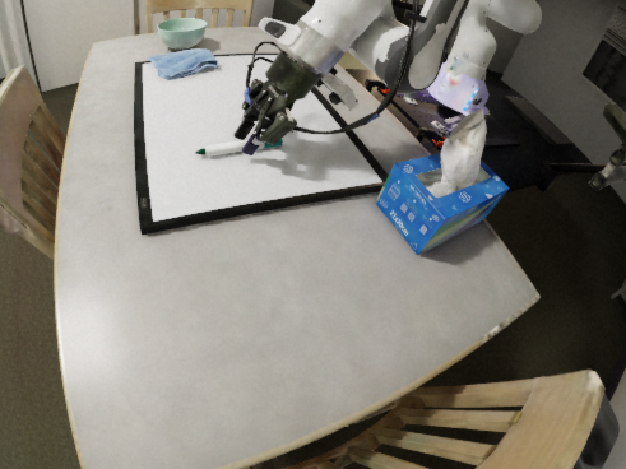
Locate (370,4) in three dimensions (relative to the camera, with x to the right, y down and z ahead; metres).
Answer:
(0.083, -0.320, 0.376)

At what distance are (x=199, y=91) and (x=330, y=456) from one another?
2.560 feet

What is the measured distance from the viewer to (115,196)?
1.468 ft

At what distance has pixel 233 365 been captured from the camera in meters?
0.346

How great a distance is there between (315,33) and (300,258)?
319 mm

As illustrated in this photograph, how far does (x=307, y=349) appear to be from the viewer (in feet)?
1.239

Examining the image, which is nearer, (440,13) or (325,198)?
(440,13)

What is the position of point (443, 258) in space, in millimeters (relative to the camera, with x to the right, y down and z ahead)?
(218, 39, 520)

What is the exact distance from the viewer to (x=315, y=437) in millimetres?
314

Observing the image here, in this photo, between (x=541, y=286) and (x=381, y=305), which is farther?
(x=541, y=286)

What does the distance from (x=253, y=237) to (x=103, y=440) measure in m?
0.330

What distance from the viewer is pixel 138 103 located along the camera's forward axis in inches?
22.83

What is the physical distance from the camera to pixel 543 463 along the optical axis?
0.702 feet

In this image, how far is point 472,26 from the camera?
0.648 metres

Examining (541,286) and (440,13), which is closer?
(440,13)

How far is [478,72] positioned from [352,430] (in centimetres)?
117.4

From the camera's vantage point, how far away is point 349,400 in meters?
0.348
